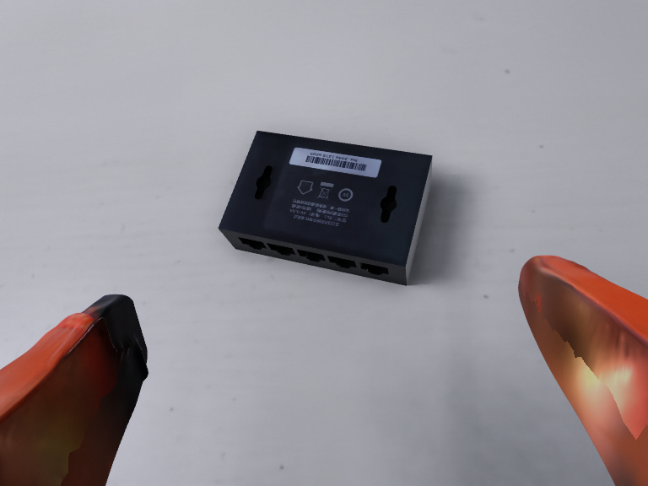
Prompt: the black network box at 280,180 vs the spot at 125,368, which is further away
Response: the black network box at 280,180

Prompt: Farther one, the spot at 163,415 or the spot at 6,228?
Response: the spot at 6,228

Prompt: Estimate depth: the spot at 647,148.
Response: 221 millimetres

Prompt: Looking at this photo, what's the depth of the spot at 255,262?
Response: 231 millimetres

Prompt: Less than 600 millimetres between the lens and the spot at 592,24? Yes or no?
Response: yes

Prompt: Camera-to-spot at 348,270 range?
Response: 217 millimetres

